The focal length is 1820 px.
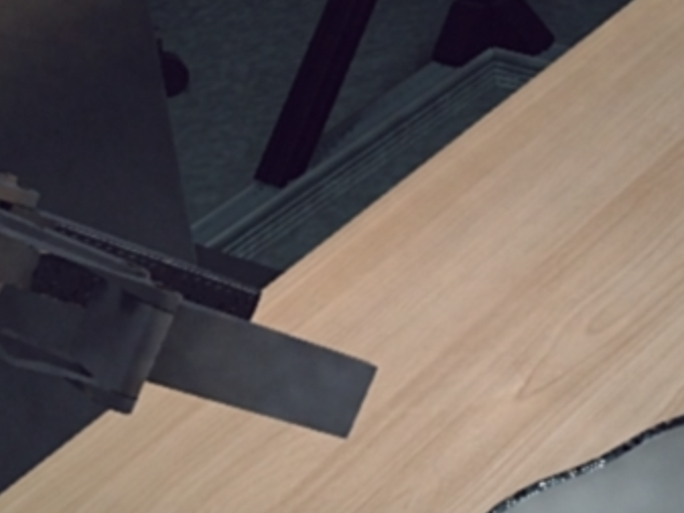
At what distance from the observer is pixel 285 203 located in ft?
6.57

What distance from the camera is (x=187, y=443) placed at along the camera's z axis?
0.67 meters

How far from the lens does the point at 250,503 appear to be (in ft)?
2.10

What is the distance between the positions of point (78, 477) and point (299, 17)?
1.87m

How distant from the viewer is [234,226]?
1.95 meters

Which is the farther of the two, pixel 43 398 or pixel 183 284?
pixel 43 398

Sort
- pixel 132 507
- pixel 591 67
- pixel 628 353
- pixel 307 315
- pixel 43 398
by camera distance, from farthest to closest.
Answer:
pixel 43 398 → pixel 591 67 → pixel 307 315 → pixel 628 353 → pixel 132 507

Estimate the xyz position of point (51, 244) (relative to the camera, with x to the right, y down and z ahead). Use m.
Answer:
(-0.071, -0.003, 0.443)

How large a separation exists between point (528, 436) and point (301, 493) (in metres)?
0.08

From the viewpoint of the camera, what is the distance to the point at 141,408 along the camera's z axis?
2.280ft

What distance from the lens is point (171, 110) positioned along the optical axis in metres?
2.31

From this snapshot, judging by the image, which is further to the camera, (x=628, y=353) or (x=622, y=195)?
(x=622, y=195)

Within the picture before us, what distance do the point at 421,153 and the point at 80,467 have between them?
4.890 ft

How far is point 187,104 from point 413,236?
5.130 feet

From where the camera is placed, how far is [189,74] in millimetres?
2386

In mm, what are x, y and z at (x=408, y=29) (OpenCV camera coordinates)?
(89, -303, 2416)

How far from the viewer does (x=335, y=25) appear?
2010mm

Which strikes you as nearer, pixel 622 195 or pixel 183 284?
pixel 183 284

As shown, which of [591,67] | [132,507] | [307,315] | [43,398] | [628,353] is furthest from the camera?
[43,398]

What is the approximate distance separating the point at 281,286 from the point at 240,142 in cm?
146.5

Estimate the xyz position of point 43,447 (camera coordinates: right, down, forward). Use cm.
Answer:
(-16.4, 10.5, 99.7)

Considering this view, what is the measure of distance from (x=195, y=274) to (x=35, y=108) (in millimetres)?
399

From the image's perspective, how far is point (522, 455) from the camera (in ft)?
2.12
